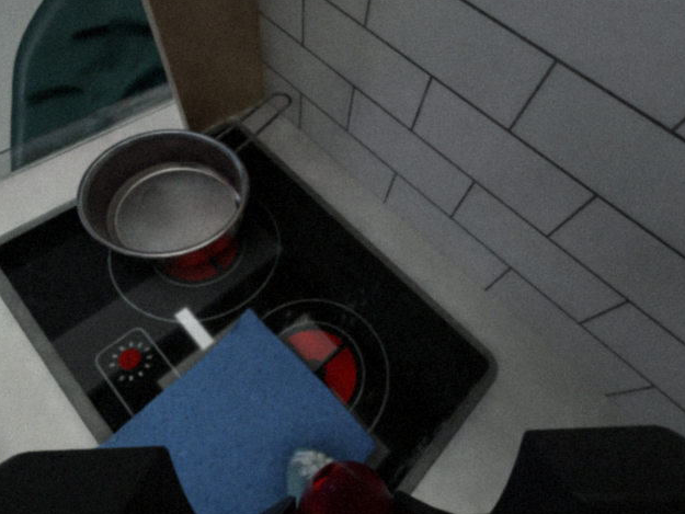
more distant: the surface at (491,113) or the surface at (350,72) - the surface at (350,72)
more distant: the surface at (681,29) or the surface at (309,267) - the surface at (309,267)
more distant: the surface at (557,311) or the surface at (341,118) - the surface at (341,118)
